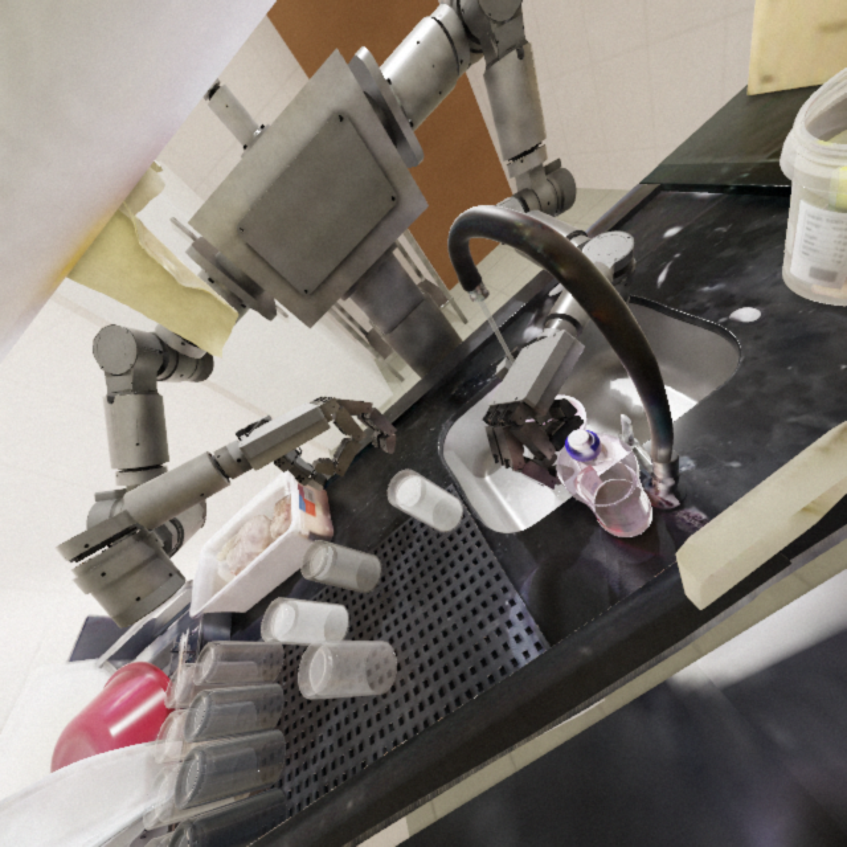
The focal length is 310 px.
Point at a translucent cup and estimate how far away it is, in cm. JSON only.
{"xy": [275, 622], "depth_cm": 46.5}
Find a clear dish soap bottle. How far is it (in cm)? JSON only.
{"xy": [612, 461], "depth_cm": 25.3}
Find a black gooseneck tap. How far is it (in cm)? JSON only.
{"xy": [559, 246], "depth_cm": 19.5}
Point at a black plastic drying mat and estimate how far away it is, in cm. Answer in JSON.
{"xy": [461, 565], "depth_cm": 47.6}
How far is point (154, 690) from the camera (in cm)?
59.5
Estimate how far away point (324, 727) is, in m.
0.47
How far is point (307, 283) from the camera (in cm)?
55.7
